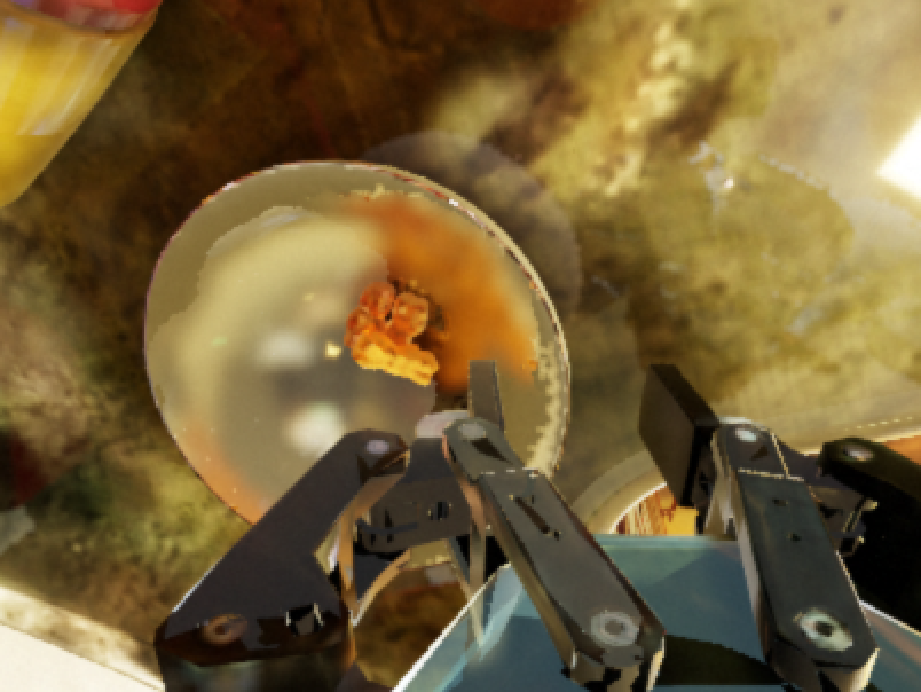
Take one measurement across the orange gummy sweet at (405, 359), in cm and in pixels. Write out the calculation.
True span ≈ 2.9 cm
Edges: (355, 345), (437, 369)
Span in pixels = √((437 − 355)² + (369 − 345)²) = 85 px
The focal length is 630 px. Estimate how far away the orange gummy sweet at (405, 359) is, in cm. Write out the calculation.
Distance from the camera = focal length × true span / span in pixels = 630 × 2.9 / 85 = 21.5 cm
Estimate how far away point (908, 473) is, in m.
0.12
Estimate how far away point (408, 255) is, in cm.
20.9
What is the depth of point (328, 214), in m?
0.19
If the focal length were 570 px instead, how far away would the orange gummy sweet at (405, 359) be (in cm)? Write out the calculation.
Distance from the camera = focal length × true span / span in pixels = 570 × 2.9 / 85 = 19.4 cm
